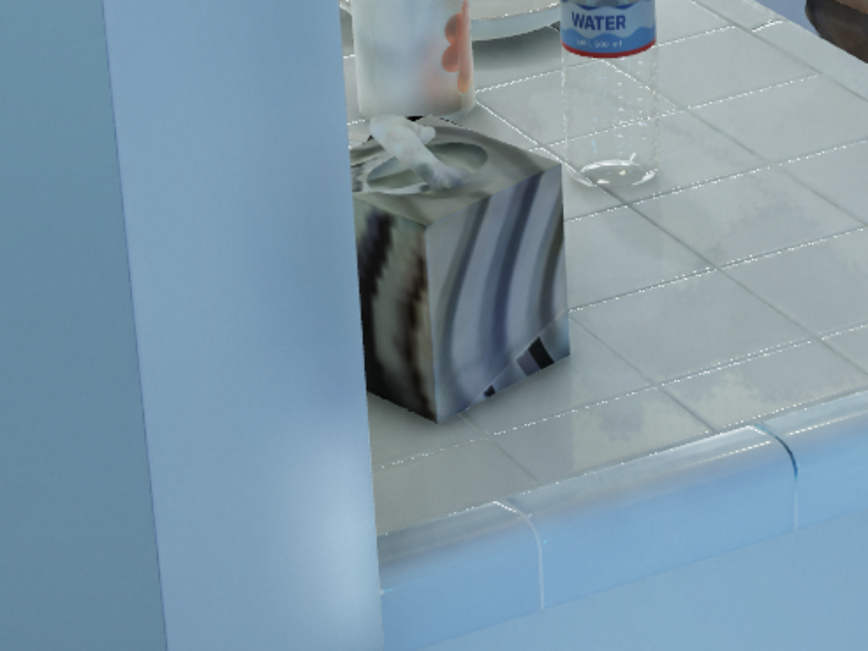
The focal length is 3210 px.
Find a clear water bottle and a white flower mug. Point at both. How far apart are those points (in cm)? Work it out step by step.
Clear water bottle: at (624, 153), depth ~ 211.6 cm
White flower mug: at (430, 48), depth ~ 222.9 cm
Gap across the image ~ 13.9 cm
Depth gap = 222.9 - 211.6 = 11.3 cm
Distance = sqrt(gap across the image**2 + depth gap**2) = sqrt(13.9**2 + 11.3**2) = 17.9 cm
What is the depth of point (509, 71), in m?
2.332
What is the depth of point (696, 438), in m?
1.821
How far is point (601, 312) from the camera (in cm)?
197.2
